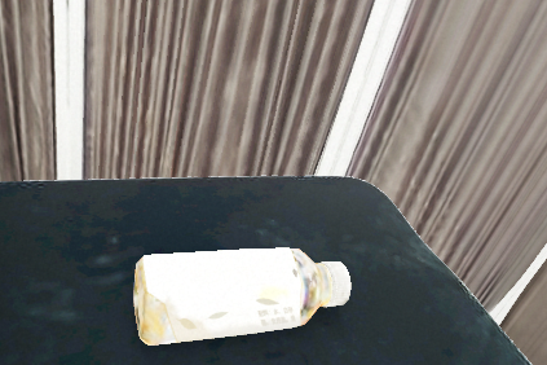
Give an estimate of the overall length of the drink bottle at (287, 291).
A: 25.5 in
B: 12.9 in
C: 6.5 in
C
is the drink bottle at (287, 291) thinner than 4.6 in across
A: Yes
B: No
A
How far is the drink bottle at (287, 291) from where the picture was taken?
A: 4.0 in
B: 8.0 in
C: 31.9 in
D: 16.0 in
D
